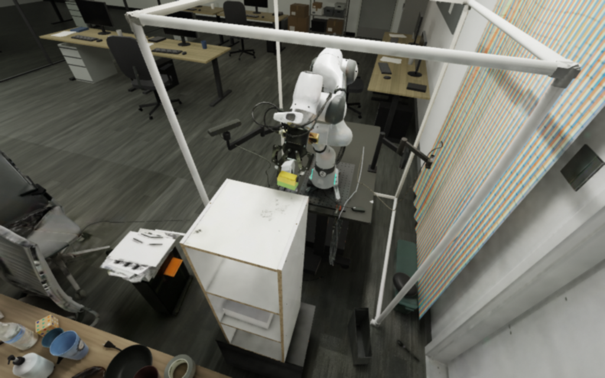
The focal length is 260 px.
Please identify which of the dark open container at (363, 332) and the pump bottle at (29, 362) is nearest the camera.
the pump bottle

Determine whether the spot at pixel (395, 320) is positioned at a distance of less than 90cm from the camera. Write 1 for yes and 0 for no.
0

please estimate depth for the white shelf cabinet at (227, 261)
106cm

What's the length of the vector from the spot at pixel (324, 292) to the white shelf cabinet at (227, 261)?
128cm

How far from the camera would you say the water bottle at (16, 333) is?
108cm

